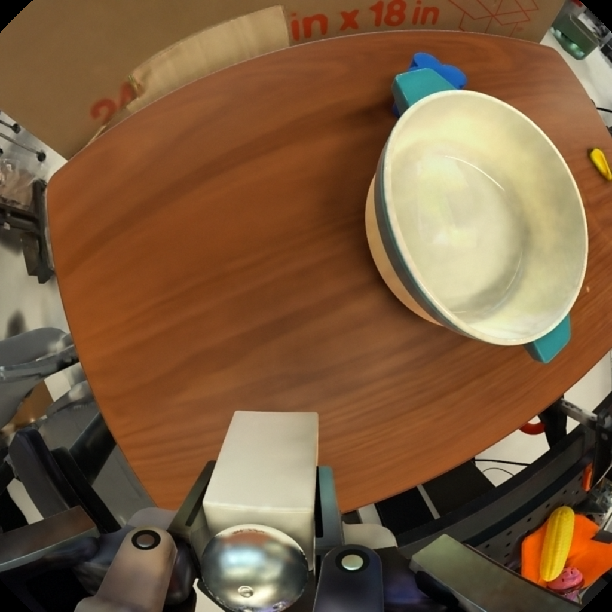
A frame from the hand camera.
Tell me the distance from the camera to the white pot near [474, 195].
0.153 m.
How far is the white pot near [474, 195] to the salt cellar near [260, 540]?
0.202 m.
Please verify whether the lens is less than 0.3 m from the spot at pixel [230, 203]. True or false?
True.
